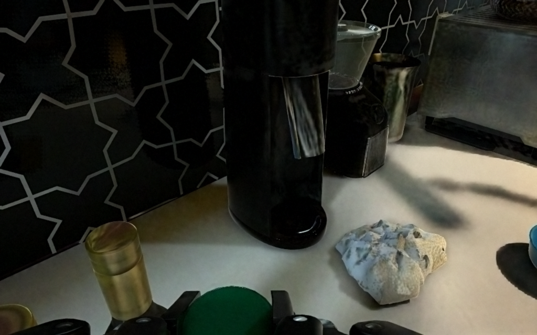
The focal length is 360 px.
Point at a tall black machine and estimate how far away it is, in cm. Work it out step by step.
Position in the image: (288, 130)
Endpoints: (224, 124), (326, 124)
Apparent span = 326 - 224 = 102 px
Physical span ≈ 14.4 cm
Distance = focal length × physical span / apparent span = 360 × 14.4 / 102 = 50.8 cm
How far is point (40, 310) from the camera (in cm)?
45.5
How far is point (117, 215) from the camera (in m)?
0.583
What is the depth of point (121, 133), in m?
0.534
